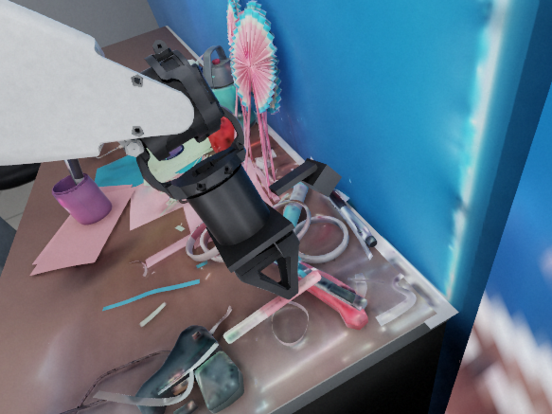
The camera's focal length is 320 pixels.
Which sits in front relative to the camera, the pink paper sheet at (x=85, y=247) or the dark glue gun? The dark glue gun
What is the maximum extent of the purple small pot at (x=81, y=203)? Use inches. 4.1 in
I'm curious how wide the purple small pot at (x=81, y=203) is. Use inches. 2.8 in
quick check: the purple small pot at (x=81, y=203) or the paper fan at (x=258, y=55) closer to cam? The paper fan
